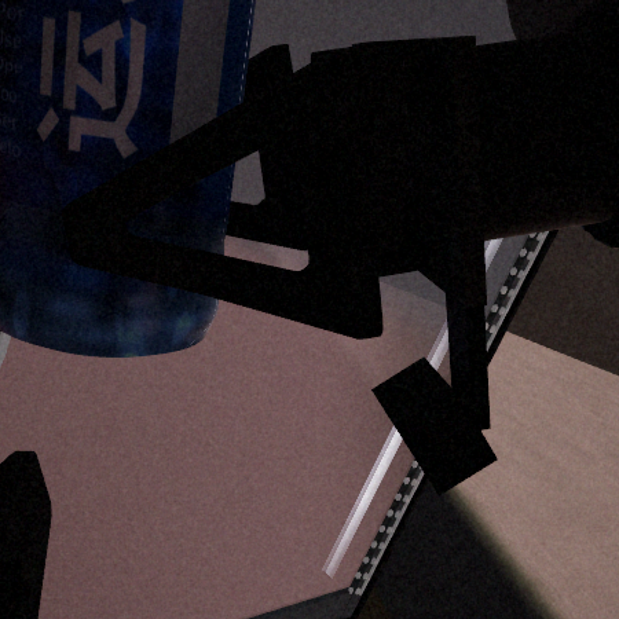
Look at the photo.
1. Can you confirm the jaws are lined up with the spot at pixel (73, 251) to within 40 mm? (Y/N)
N
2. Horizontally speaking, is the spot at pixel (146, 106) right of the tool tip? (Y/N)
N
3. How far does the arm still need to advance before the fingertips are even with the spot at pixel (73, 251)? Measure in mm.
91 mm
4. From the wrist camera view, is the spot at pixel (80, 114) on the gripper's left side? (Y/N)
Y
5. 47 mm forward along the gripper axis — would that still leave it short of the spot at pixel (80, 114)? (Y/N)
Y
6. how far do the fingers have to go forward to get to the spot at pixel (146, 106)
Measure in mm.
109 mm
